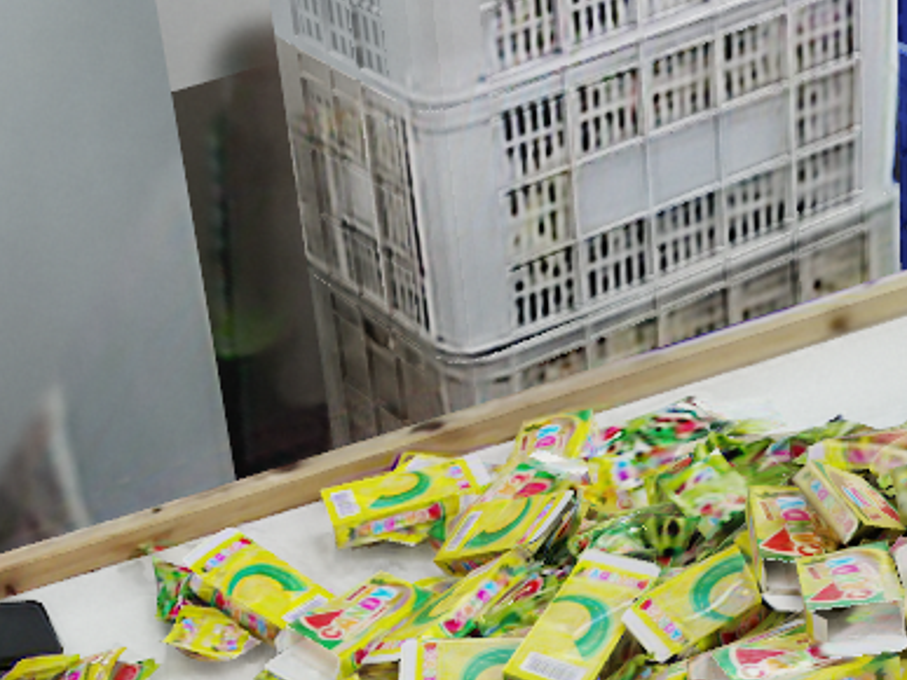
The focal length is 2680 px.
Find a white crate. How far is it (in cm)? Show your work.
Position in the image: (622, 139)
Edges: (300, 210), (897, 113)
Apparent size = √((897 - 300)² + (210 - 113)²) = 605 px
Real size ≈ 68.3 cm
Distance = focal length × real size / apparent size = 2680 × 68.3 / 605 = 302.6 cm
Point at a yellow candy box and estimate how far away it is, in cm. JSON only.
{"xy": [251, 585], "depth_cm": 193.7}
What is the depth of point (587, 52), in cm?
281.0
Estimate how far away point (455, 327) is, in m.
2.90
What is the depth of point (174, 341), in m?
3.21
